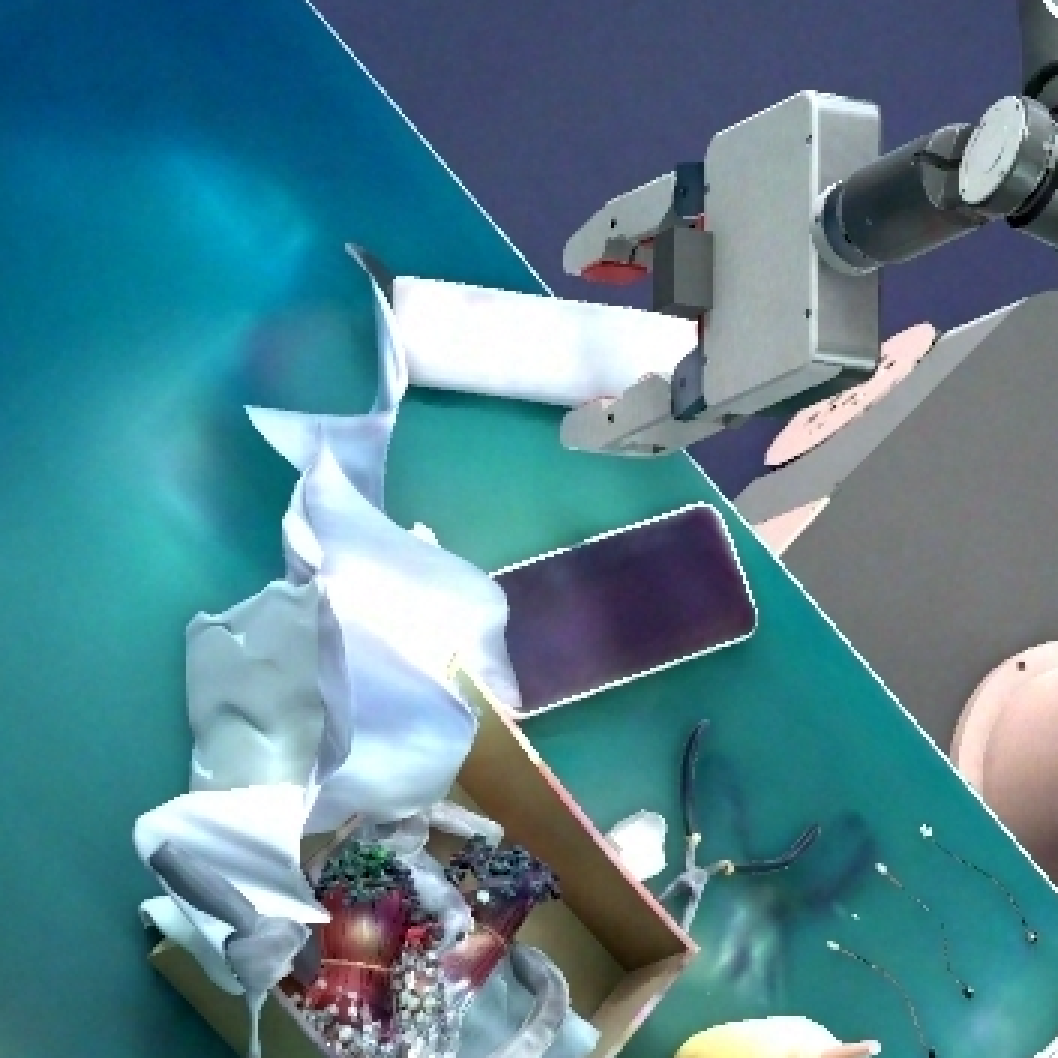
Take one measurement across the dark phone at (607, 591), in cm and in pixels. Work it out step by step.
Real size ≈ 7.8 cm
Endpoints: (589, 539), (638, 680)
Size in the image = √((638 - 589)² + (680 - 539)²) = 149 px
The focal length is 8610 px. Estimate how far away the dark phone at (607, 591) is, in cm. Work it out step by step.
Distance = focal length · real size / size in the image = 8610 · 7.8 / 149 = 450.7 cm
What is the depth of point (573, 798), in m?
4.490
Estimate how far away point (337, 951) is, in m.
4.313
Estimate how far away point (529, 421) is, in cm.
451.9
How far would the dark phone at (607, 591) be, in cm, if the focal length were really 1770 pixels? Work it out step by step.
Distance = focal length · real size / size in the image = 1770 · 7.8 / 149 = 92.7 cm
